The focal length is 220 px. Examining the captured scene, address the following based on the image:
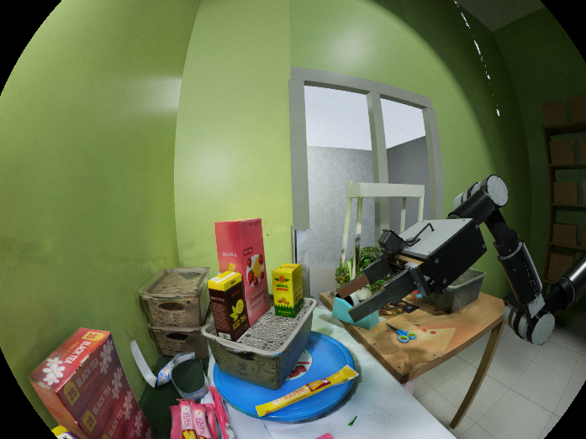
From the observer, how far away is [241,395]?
0.331 m

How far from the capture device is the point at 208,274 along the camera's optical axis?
0.635m

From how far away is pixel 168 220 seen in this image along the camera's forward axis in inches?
31.36

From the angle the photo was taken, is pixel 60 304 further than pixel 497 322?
No

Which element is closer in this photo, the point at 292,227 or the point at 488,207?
the point at 488,207

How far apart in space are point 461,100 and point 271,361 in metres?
2.023

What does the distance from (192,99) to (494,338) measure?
5.429 feet

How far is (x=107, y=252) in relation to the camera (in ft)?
1.169

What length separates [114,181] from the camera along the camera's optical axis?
39.7cm

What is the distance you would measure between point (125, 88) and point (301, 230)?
2.886 feet

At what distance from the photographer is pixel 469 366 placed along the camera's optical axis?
99.1cm

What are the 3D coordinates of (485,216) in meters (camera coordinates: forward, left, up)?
(0.241, -0.278, 0.006)

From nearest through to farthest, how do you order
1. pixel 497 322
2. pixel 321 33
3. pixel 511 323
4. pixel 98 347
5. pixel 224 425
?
1. pixel 98 347
2. pixel 224 425
3. pixel 511 323
4. pixel 497 322
5. pixel 321 33

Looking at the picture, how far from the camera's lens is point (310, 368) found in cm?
41.5

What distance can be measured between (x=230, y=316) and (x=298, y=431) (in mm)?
266

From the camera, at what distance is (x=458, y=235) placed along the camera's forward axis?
0.192 m

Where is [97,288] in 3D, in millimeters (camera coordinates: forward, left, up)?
(303, 376, -130)
